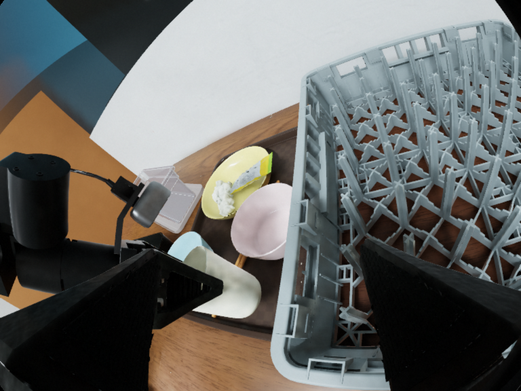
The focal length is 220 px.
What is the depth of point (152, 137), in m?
0.77
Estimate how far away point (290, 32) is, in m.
0.40
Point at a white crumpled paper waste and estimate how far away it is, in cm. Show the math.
Position in the image: (226, 202)
Opposite edges: (213, 199), (233, 196)
Size in pixels = √((233 - 213)² + (199 - 196)²) = 20 px
Actual size ≈ 4.4 cm
Distance = focal length × actual size / size in pixels = 220 × 4.4 / 20 = 48.4 cm
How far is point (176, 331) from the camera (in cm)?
35.7
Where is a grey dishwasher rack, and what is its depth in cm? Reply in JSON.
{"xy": [311, 354], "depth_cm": 16.1}
